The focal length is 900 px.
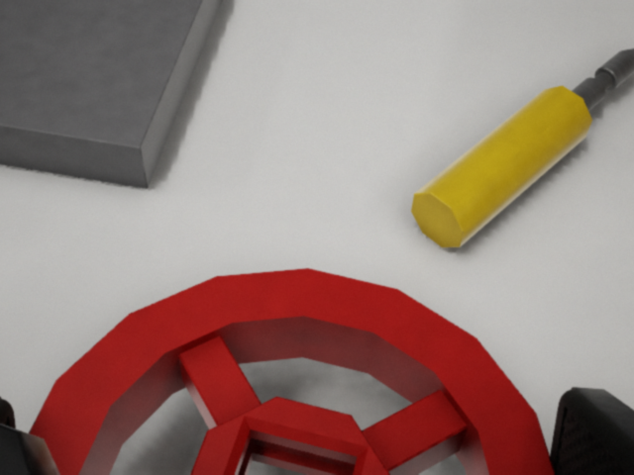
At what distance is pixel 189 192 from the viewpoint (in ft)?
0.627

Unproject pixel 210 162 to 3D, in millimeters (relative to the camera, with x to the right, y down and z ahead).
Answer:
(-23, -16, 196)

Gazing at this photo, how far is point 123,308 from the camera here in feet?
0.569

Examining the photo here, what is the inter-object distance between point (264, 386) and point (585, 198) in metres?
0.082

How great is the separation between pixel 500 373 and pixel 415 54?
4.34 inches

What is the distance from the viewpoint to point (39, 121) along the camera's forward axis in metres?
0.184

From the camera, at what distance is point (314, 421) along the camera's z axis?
12.4 cm

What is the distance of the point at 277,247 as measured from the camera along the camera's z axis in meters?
0.183

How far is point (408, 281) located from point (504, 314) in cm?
2.0

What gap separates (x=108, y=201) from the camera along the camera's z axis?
0.189 m

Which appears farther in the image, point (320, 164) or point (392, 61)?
point (392, 61)

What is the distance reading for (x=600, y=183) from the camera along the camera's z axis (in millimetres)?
196

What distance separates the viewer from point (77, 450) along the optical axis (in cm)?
12.1

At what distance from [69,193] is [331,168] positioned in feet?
0.182

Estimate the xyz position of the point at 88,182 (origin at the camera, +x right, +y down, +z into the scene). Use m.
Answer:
(-0.048, -0.012, 0.192)

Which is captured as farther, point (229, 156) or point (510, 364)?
point (229, 156)

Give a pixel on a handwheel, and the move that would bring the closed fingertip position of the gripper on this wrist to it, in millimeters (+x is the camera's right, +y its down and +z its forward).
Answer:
[376, 340], offset (13, -14, 10)

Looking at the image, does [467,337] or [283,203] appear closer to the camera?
[467,337]
